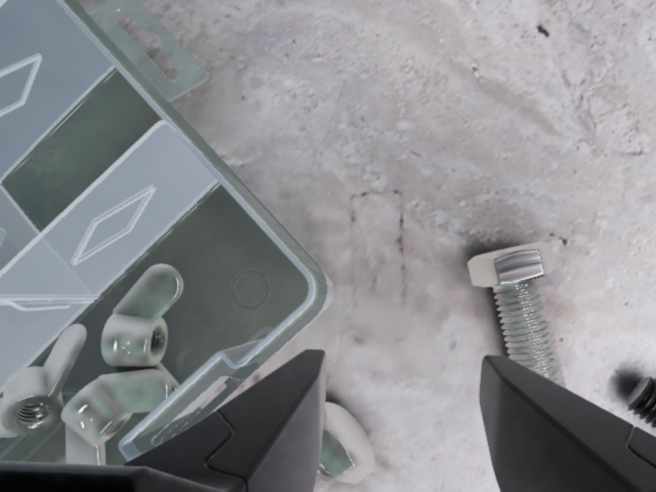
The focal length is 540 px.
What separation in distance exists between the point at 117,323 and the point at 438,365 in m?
0.112

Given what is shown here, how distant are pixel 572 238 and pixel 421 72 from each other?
80mm

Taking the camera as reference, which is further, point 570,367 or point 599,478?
point 570,367

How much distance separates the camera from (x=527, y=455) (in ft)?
0.264

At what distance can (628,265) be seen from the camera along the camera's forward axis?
178mm

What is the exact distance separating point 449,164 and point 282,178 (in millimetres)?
62

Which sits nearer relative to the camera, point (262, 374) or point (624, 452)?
point (624, 452)

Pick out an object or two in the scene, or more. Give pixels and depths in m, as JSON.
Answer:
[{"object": "silver screw", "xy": [525, 335], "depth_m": 0.166}]

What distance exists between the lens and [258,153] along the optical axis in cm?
20.6

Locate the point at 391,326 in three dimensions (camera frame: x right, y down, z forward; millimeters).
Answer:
(22, 29, 190)

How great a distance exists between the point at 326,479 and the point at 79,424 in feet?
0.282

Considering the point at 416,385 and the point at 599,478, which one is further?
the point at 416,385

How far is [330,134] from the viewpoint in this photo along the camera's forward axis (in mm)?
201

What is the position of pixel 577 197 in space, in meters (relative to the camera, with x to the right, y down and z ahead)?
(0.086, -0.017, 0.183)

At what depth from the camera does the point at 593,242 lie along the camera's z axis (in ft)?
0.594

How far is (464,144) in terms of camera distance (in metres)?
0.192

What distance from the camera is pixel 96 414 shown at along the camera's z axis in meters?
0.184

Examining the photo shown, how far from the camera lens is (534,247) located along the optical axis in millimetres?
162
